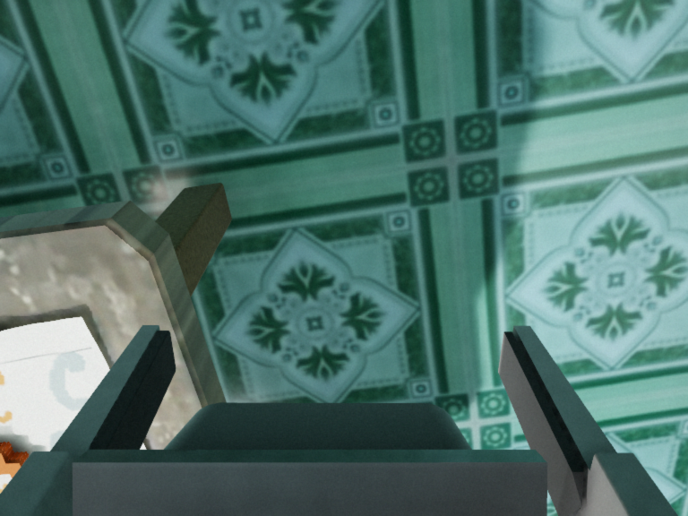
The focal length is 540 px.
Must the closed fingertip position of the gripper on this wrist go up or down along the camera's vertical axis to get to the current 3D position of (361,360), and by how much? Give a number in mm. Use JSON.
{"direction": "down", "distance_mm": 90}

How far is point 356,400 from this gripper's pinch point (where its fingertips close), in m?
0.51

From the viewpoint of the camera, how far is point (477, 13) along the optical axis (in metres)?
0.46

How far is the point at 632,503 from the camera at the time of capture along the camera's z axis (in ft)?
0.27

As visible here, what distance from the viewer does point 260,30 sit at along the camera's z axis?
0.46m

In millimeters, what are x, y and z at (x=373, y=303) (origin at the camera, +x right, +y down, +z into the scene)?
(31, 47, 570)

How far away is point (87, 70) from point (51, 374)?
34.6cm

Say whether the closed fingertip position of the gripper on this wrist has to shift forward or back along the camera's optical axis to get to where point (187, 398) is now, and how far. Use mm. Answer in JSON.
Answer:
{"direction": "forward", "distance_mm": 98}

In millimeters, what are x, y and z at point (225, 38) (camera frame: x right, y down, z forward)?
(-102, -188, 467)

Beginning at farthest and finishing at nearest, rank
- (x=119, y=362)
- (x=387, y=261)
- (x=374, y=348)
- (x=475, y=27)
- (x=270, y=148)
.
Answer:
1. (x=374, y=348)
2. (x=387, y=261)
3. (x=270, y=148)
4. (x=475, y=27)
5. (x=119, y=362)

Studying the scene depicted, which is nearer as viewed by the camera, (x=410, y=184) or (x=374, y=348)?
(x=410, y=184)

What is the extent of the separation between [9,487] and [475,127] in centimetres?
47.2

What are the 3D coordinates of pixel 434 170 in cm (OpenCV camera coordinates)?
(8.6, -8.2, 51.2)

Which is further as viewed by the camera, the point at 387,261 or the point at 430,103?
the point at 387,261

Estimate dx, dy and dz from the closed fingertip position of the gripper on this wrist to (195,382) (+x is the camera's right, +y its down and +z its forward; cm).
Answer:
(-6.1, 3.0, 9.6)

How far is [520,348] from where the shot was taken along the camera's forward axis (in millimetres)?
129

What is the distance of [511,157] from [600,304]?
7.55 inches

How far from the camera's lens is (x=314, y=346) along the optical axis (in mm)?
592

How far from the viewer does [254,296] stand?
567 mm

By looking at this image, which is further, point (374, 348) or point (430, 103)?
point (374, 348)

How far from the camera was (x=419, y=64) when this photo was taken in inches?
18.66

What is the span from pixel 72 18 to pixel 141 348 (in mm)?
444

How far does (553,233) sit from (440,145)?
0.479ft

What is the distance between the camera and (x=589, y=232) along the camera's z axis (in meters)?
0.54

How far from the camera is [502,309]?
572 mm

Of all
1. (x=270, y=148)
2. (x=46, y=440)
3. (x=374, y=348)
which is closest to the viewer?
(x=46, y=440)

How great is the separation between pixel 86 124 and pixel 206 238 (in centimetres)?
17.1
